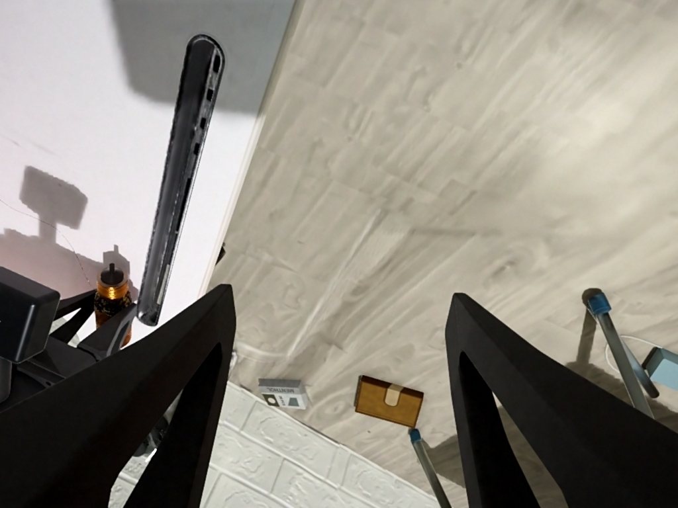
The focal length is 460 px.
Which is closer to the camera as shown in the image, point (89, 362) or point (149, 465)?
point (149, 465)

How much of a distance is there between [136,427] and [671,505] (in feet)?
0.216

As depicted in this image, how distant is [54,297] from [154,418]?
0.771 ft

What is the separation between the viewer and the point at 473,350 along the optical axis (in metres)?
0.097

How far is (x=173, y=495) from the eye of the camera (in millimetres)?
90

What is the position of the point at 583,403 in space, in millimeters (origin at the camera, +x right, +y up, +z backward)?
(35, -21, -66)

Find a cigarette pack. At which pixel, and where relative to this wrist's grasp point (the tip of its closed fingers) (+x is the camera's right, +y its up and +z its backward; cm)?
[284,392], offset (-10.6, -25.5, -77.0)

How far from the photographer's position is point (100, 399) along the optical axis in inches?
2.44

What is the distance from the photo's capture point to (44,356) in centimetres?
31.0

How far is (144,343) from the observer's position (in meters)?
0.079

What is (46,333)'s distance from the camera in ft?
0.889

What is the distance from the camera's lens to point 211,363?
105 millimetres

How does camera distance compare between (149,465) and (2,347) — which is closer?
(149,465)

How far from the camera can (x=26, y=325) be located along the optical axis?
0.252 m

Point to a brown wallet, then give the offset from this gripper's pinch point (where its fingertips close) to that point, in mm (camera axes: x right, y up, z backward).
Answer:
[396, 401], offset (102, -250, -705)

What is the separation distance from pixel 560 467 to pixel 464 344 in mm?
41

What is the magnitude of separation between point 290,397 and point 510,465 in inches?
33.17

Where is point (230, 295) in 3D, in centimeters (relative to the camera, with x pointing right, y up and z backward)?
(-2.7, -1.0, -11.3)

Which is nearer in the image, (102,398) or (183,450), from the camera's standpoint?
(102,398)
